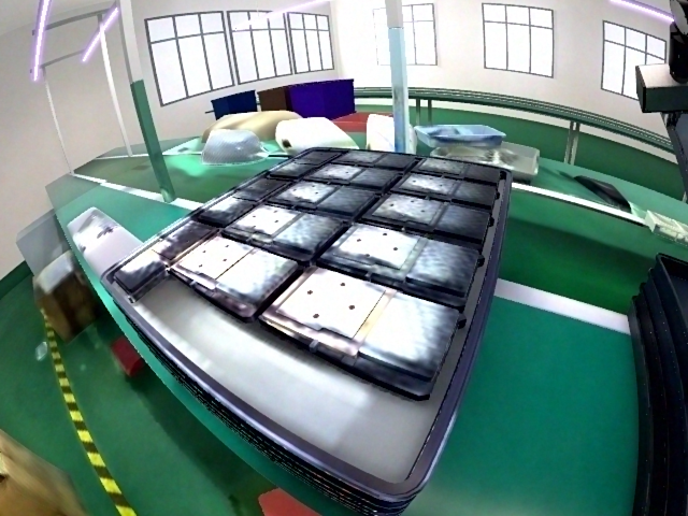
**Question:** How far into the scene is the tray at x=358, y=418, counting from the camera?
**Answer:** 138 mm.

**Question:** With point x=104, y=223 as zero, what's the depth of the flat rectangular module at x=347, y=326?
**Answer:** -598 mm.

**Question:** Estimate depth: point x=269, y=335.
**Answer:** 190 mm.

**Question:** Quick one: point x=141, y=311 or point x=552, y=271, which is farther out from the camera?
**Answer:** Point x=552, y=271.

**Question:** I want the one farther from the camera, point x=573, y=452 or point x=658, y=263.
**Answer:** Point x=658, y=263.

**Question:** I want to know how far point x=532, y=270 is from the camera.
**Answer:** 456 mm.

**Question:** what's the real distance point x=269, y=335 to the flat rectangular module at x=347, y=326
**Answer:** 55 mm.

